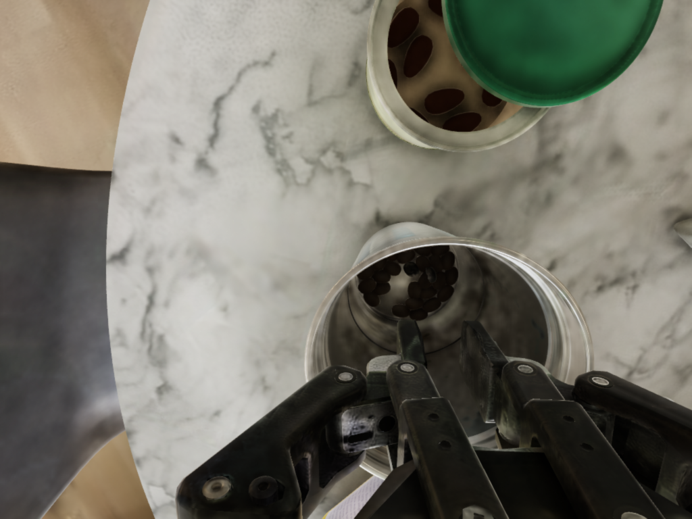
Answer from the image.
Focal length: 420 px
Estimate the distance that separates the point at (145, 451) and the point at (590, 450). Report lengths in inches. No need to be exact.

12

Give the depth of the point at (590, 450) relative to the camera. Report lengths in inches. No need to be exact.

3

Could you work out the distance between the point at (228, 490) and the point at (375, 44), in inches? No need to be exact.

6

Report the depth value at the point at (330, 160). Report lengths in inches. No need to be exact.

10

which one closer to camera, the point at (349, 405) or the point at (375, 44)?

point at (349, 405)

Report the depth value at the point at (145, 451). Report lengths in inches. No need to be exact.

12

